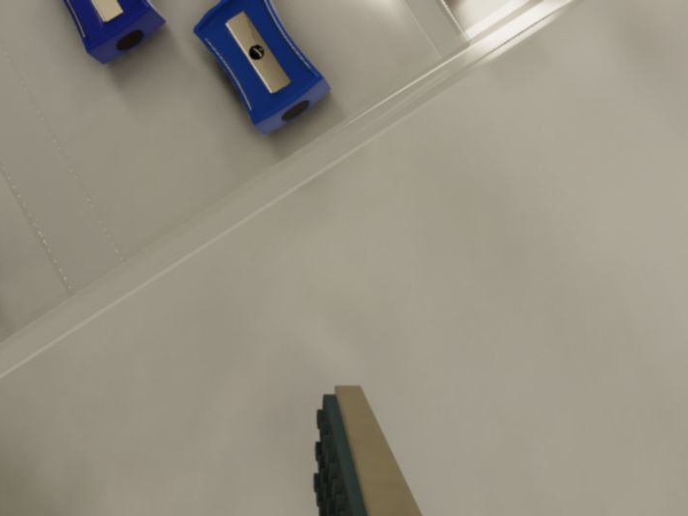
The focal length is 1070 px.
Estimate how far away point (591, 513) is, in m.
0.244
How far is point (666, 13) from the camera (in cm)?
24.6
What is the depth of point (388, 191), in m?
0.261
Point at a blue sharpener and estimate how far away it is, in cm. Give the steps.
Pixel: (263, 91)
Endpoints: (229, 77), (290, 37)
Apparent size = sqrt((290 - 229)^2 + (77 - 37)^2) = 73 px
True size ≈ 1.7 cm
Depth = focal length * true size / apparent size = 1070 * 1.7 / 73 = 24.9 cm
